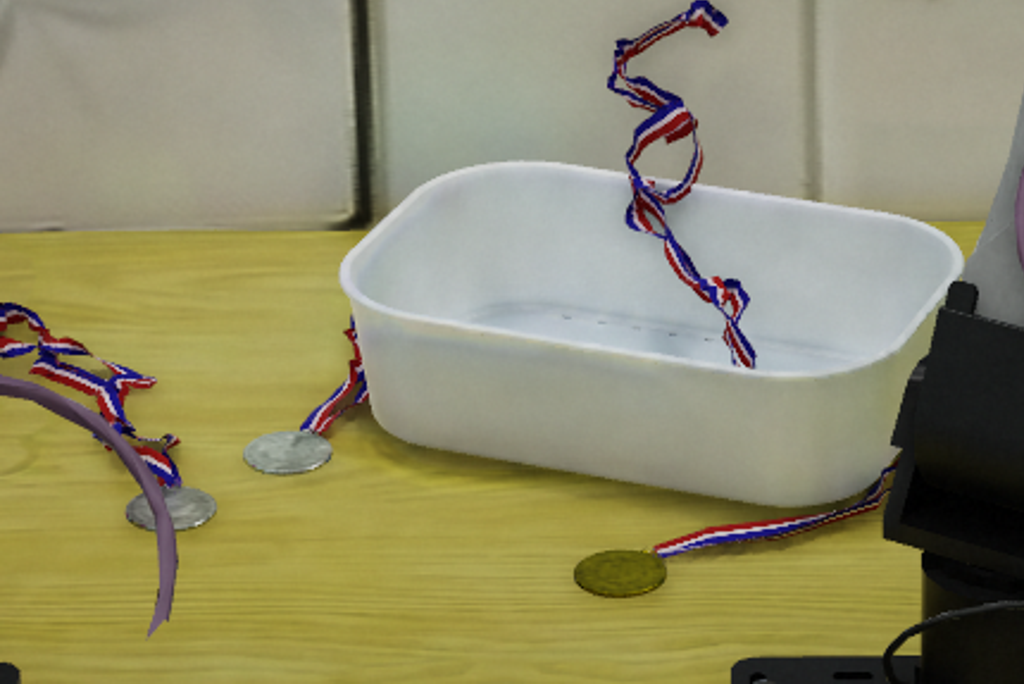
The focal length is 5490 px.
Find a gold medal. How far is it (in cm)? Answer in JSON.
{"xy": [641, 573], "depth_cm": 215.2}
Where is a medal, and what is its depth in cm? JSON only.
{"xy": [86, 384], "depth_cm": 230.8}
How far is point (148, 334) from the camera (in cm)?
235.7
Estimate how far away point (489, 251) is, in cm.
236.2
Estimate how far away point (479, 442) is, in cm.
224.1
